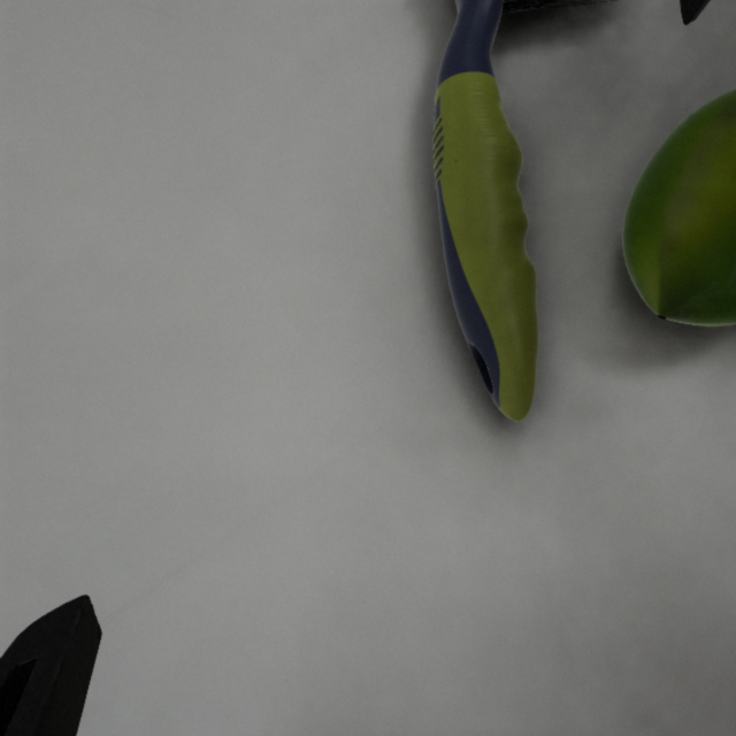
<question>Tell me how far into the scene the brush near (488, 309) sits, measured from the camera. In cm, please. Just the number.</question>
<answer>23.9</answer>
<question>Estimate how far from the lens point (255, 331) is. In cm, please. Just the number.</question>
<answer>26.7</answer>
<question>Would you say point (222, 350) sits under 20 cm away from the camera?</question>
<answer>No.</answer>
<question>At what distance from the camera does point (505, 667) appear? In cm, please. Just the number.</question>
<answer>24.4</answer>
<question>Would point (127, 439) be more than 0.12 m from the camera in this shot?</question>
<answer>Yes.</answer>
